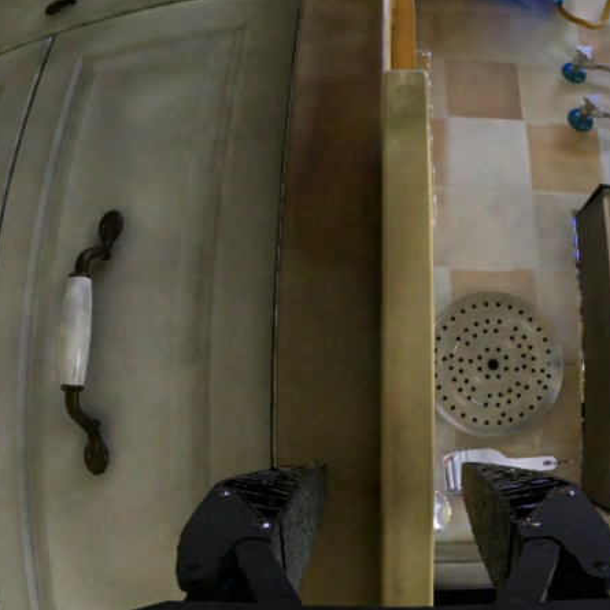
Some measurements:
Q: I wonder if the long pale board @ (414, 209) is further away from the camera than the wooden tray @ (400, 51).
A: No
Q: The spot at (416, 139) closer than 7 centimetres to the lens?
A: No
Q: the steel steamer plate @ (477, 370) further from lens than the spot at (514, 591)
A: Yes
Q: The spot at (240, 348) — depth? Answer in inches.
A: About 10.3 inches.
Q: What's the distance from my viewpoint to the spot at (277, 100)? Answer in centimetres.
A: Depth: 29.1 centimetres.
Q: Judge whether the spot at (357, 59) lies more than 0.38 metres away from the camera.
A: No
